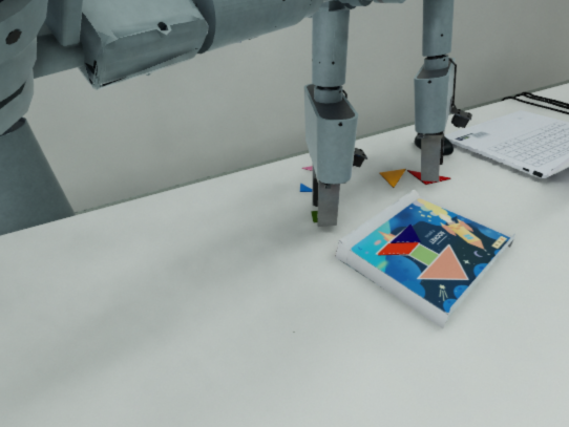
Which sits closer to the camera, the surface at (218, 287) or the white laptop near (542, 136), in this frame? Answer in JSON. -> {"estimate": "surface at (218, 287)"}
Which sits closer to the camera, the surface at (155, 249) or the surface at (387, 426), in this frame? Answer in JSON. -> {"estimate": "surface at (387, 426)"}
Which sits closer to the camera, the surface at (217, 317) or the surface at (567, 223), in this frame? Answer in JSON. -> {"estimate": "surface at (217, 317)"}
Which sits closer to the camera, the surface at (456, 208) or the surface at (384, 280), in this frame? Answer in JSON. -> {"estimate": "surface at (384, 280)"}
